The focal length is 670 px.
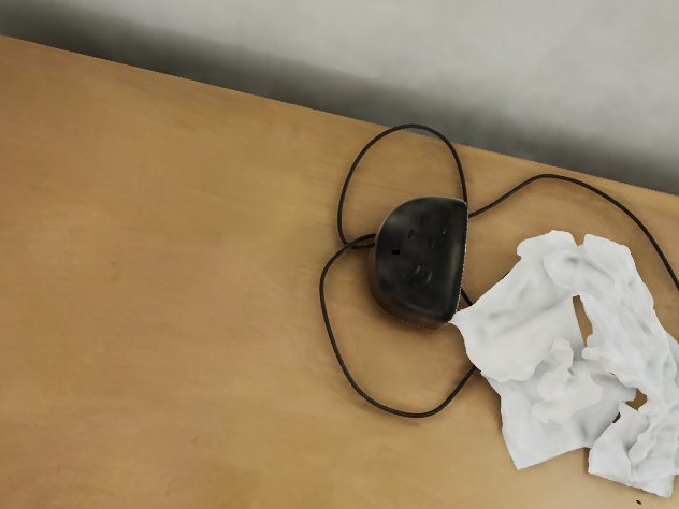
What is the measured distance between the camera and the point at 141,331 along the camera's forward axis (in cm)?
48.6

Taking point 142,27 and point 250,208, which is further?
point 142,27

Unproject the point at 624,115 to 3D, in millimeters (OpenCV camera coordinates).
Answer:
(242, -118, 576)

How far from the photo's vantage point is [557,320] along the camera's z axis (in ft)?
1.576

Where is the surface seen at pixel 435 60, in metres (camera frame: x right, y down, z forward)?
(0.079, -0.160, 0.554)

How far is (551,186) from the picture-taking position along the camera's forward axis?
58.0 cm

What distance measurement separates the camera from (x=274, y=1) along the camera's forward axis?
0.521m

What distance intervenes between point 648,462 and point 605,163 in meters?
0.283

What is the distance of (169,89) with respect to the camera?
1.810 feet

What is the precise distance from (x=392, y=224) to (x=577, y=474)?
0.758 feet

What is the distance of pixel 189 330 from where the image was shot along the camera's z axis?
19.35 inches

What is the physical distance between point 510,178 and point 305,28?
0.213m

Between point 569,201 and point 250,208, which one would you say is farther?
point 569,201

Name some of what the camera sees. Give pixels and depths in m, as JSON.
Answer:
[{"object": "white tissue", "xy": [543, 392], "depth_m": 0.463}, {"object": "black cable", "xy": [461, 383], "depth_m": 0.504}]

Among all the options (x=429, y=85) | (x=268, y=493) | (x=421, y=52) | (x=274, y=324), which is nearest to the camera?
(x=268, y=493)

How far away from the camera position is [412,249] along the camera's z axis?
494 millimetres

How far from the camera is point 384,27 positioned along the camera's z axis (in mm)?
527

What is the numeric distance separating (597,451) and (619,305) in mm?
111
